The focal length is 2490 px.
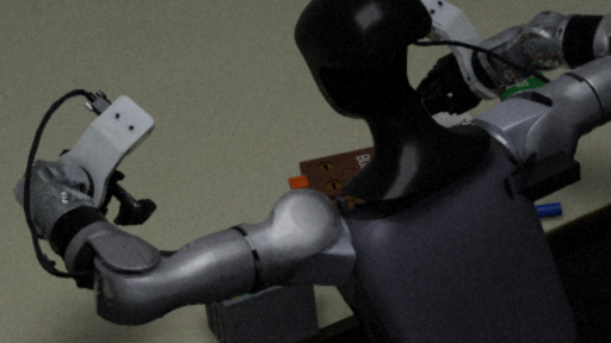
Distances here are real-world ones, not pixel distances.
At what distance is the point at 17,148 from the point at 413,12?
0.85 m

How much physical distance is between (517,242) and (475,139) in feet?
0.37

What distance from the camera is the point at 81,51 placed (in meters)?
3.25

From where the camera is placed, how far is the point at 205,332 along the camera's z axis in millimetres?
2748

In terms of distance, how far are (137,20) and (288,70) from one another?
0.25 meters

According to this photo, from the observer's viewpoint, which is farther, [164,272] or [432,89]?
[432,89]

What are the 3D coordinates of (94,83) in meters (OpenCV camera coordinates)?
(-0.270, -0.112, 3.182)

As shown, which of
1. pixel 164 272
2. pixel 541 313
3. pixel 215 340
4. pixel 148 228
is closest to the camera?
pixel 164 272

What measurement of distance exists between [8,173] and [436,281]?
0.78 m

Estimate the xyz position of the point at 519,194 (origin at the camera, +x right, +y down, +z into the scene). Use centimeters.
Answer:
(21.2, 2.3, 247.0)

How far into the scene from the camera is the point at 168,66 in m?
3.20

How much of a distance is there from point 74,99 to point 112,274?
859mm

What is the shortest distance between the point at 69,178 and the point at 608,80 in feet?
1.83

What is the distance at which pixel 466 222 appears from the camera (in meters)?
2.44

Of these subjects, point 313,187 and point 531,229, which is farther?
point 313,187

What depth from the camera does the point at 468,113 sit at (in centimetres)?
304.7

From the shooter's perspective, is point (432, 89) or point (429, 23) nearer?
point (429, 23)

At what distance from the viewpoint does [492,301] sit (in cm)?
247.0

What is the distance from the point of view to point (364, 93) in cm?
249.3

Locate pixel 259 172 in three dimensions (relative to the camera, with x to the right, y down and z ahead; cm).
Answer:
(-5.5, 0.1, 298.8)

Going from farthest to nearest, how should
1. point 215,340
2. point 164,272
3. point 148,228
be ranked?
point 148,228 > point 215,340 > point 164,272

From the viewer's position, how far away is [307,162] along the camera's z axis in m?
2.83

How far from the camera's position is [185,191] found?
9.747 feet
